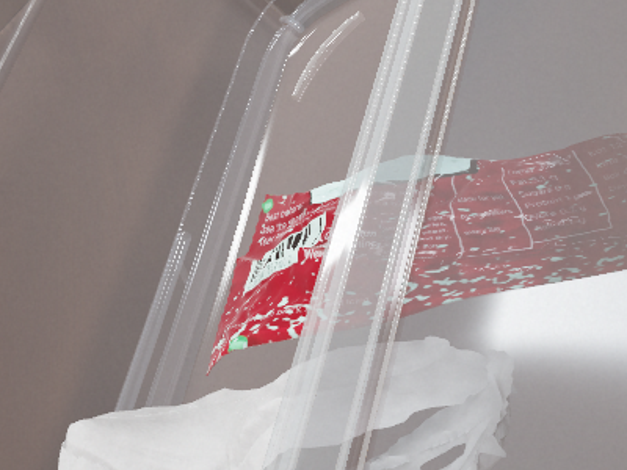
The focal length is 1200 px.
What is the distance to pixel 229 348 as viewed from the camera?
31.9 cm

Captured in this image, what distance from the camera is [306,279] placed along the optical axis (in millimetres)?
302

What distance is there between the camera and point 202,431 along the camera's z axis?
0.890ft

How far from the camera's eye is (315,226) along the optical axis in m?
0.316

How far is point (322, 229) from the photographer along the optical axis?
1.028 ft

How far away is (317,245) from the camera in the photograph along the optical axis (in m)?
0.309

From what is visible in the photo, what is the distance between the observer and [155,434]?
271mm

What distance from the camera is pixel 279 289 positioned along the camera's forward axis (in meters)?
0.310

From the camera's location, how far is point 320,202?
323 millimetres
